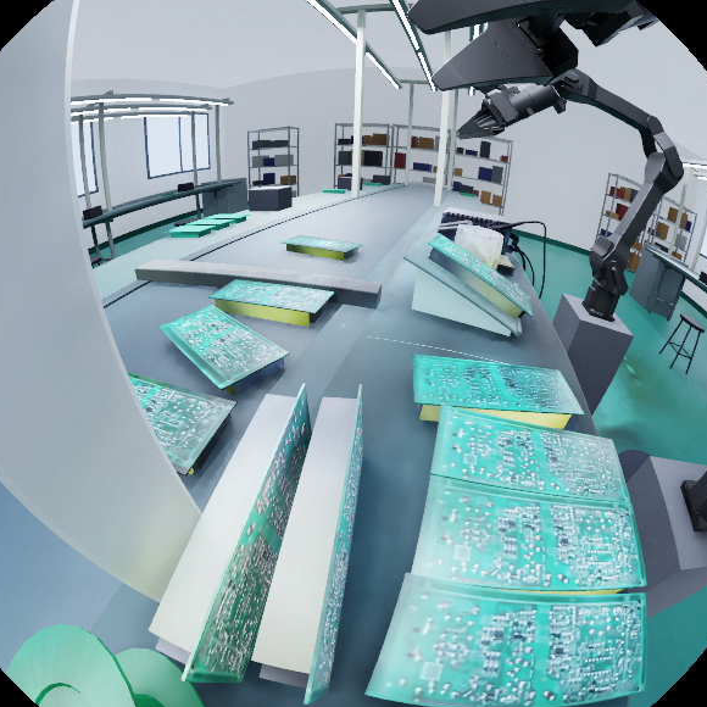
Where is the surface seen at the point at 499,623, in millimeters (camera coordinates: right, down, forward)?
(80, 144, 115)

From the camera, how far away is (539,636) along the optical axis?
0.103 meters

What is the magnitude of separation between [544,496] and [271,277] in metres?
0.464

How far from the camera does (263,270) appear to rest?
0.516m

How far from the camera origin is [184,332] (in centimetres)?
35.5

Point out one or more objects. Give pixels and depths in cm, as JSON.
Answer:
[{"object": "green circuit board", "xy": [215, 335], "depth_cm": 35.0}]

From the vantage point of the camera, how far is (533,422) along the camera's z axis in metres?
0.270

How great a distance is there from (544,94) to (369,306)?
0.497m

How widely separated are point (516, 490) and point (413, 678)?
0.463ft

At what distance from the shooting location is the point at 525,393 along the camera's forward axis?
0.279 meters

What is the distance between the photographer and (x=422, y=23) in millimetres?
63

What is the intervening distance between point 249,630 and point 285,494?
0.086 meters

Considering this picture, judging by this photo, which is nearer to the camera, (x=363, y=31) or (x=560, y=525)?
(x=560, y=525)

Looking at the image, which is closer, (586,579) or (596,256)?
(586,579)

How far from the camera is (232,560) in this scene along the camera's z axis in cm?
10.6

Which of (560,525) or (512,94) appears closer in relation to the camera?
(560,525)

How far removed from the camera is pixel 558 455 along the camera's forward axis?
0.214 metres

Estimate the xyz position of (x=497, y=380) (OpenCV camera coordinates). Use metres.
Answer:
(0.144, 0.027, 0.294)
